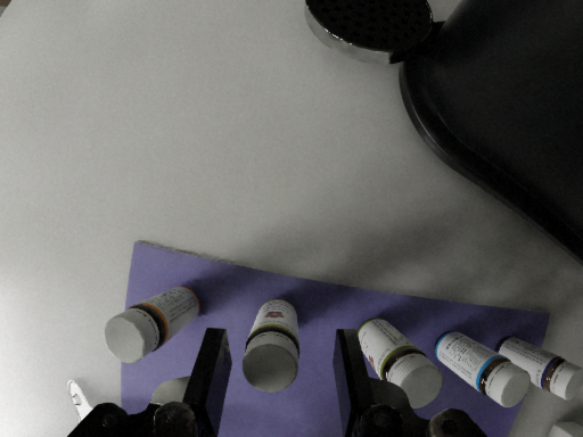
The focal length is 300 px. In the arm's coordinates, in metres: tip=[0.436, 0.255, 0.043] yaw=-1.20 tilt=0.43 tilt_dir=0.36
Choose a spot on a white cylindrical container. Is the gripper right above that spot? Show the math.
White cylindrical container: at (375, 341)
Spot straight below the gripper: (284, 307)
Gap right in the picture ≈ 0.048 m
Gap up in the picture ≈ -0.011 m
Picture right, in the arm's axes = (cos(yaw), sin(yaw)) = (cos(-1.20), sin(-1.20)) = (0.362, -0.932)
Picture up, in the arm's axes = (-sin(yaw), cos(yaw)) = (0.932, 0.362)
Move = gap right × picture right + gap up × picture up = 0.048 × (0.362, -0.932) + (-0.011) × (0.932, 0.362) = (0.007, -0.049) m
Goal = tip + move = (0.436, 0.255) + (0.007, -0.049) = (0.443, 0.206) m
Length of the move = √(0.007² + (-0.049)²) = 0.049 m
Lined up (within 0.02 m)? 0.049 ≥ 0.02, so no
